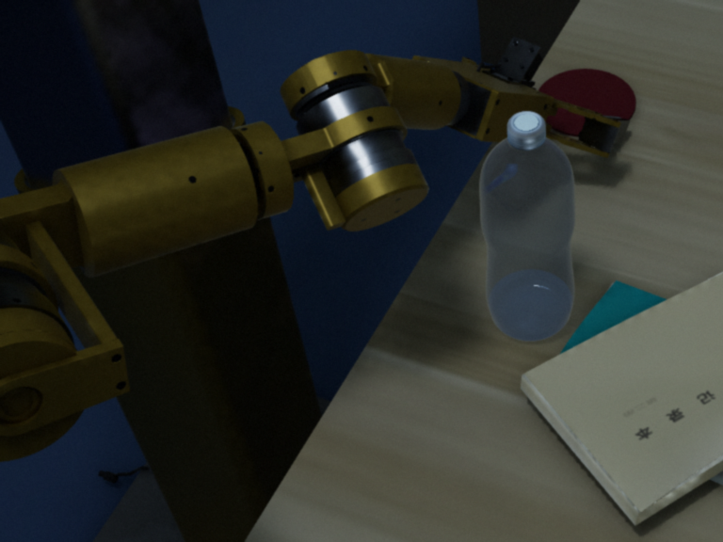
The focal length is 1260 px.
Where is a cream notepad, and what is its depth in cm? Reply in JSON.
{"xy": [648, 438], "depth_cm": 88.9}
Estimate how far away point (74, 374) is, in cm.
62.6
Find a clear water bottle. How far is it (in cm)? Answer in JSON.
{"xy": [511, 215], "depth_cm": 87.9}
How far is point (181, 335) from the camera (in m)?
1.20
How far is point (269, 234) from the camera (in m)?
1.27
